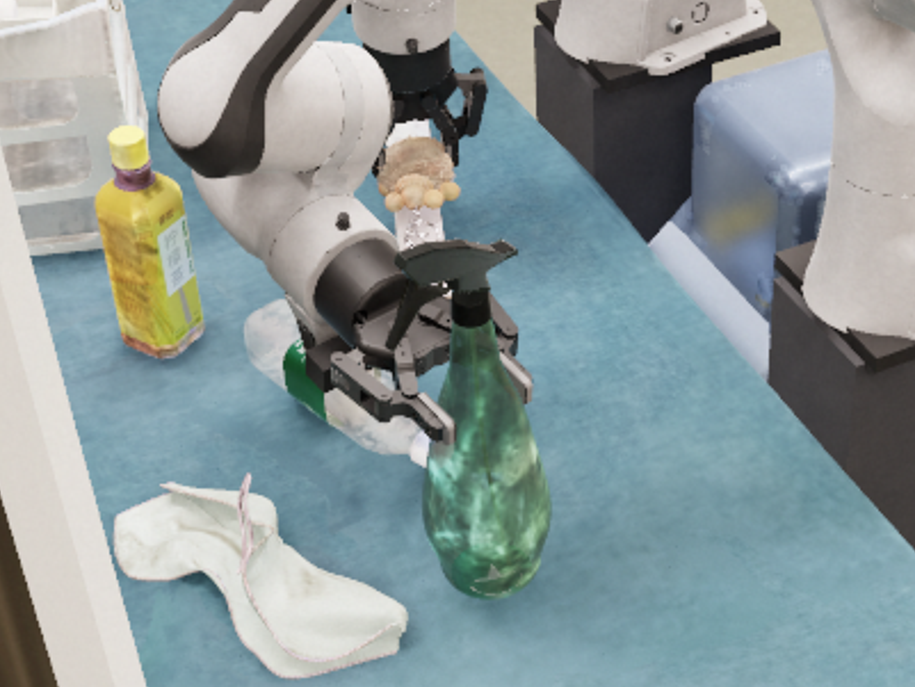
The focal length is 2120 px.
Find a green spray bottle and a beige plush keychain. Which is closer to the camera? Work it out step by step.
Green spray bottle: at (496, 475), depth ≈ 150.8 cm
Beige plush keychain: at (420, 170), depth ≈ 189.8 cm
Comparison: 150.8 < 189.8
Closer: green spray bottle
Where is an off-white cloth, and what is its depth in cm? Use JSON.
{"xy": [238, 548], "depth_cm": 164.9}
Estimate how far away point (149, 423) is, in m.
1.77
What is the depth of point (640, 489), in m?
1.71
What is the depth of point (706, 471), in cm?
172.3
